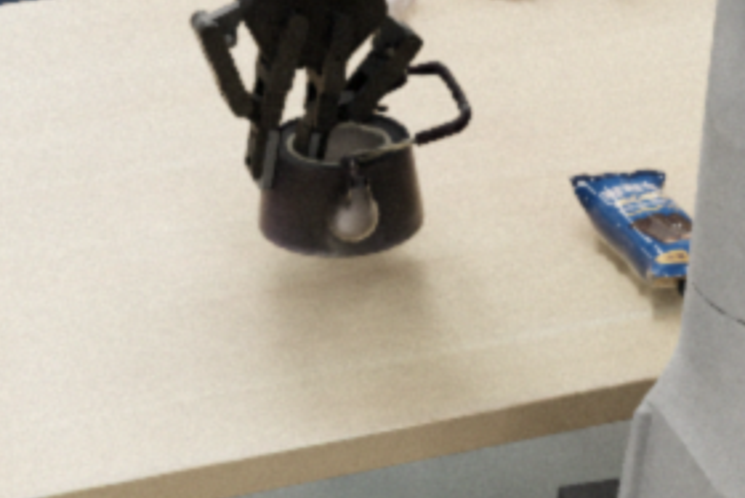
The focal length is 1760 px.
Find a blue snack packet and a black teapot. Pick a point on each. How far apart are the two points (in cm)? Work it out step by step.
Blue snack packet: at (631, 227), depth ~ 100.4 cm
Black teapot: at (379, 155), depth ~ 98.4 cm
Offset across the image ~ 15.2 cm
Depth offset = 100.4 - 98.4 = 2.0 cm
Total distance = sqrt(offset across the image**2 + depth offset**2) = sqrt(15.2**2 + 2.0**2) = 15.3 cm
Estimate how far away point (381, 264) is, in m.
1.043
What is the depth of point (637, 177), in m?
1.053
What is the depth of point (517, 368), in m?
0.937
